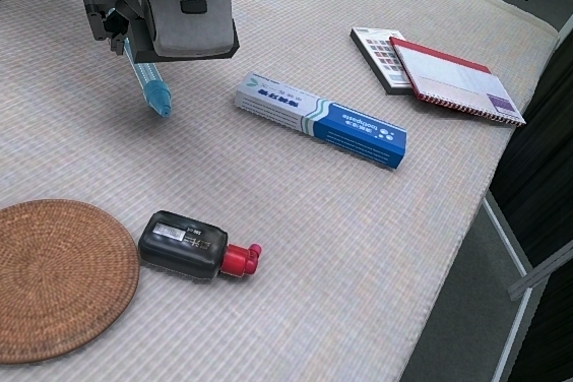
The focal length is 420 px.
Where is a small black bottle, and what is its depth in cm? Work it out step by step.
Location: (181, 251)
Edge pixels: (143, 232), (224, 257)
Apparent size = sqrt((224 - 143)**2 + (257 - 232)**2) = 85 px
Real size ~ 7.6 cm
Distance from the camera = focal length * real size / apparent size = 420 * 7.6 / 85 = 37.6 cm
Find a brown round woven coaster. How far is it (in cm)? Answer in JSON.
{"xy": [26, 298], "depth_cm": 34.0}
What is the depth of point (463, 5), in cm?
95.3
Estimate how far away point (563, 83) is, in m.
1.26
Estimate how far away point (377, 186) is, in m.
0.52
